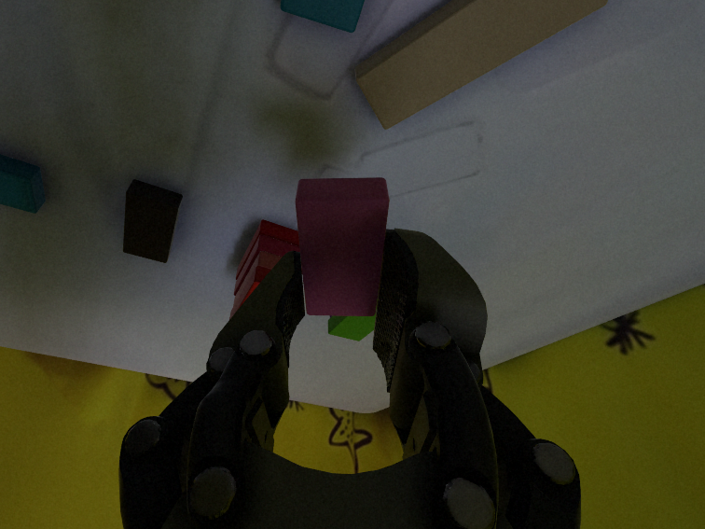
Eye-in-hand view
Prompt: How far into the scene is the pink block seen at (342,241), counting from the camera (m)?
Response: Around 0.118 metres.

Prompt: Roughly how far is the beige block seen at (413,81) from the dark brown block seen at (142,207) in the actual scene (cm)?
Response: About 16.3 centimetres, straight-line.

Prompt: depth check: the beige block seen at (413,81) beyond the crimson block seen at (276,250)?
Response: No.

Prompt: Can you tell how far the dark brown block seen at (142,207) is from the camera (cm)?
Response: 19.4 centimetres or so.

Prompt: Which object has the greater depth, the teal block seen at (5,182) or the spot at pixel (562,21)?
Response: The farther one is the teal block seen at (5,182).

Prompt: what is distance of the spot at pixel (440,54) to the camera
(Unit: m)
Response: Its depth is about 0.145 metres.

